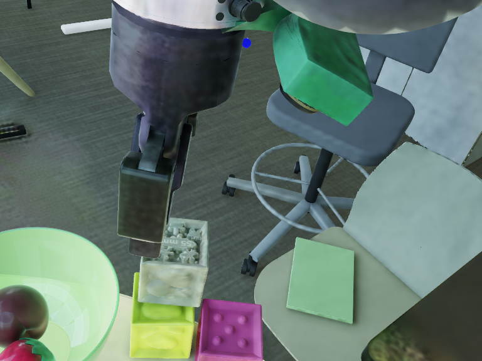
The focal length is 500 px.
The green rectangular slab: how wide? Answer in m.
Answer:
Around 0.17 meters
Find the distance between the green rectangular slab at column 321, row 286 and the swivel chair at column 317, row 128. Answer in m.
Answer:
Around 0.49 meters
